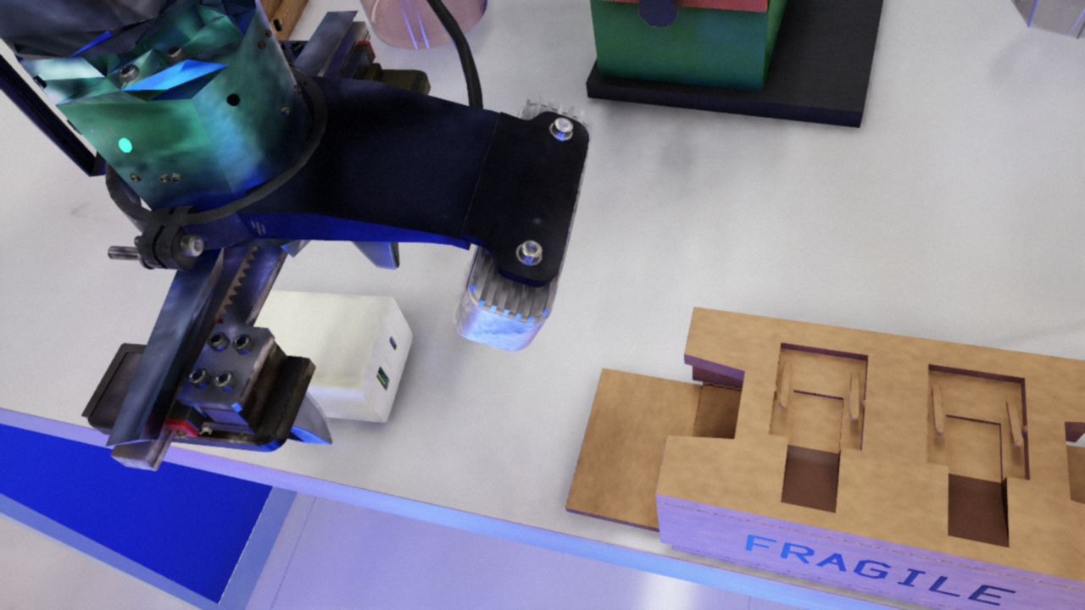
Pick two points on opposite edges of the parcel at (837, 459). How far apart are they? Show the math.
True span ≈ 8.2 cm
Edges: (821, 582), (856, 328)
Span in the image = √((856 − 821)² + (582 − 328)²) = 256 px
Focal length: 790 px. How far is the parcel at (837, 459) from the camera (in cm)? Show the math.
Depth = focal length × true span ÷ span in the image = 790 × 8.2 ÷ 256 = 25.3 cm
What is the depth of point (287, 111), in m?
0.201
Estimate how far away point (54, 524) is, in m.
0.735
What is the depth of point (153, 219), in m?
0.204
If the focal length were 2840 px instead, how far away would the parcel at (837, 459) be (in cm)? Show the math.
Depth = focal length × true span ÷ span in the image = 2840 × 8.2 ÷ 256 = 91.0 cm
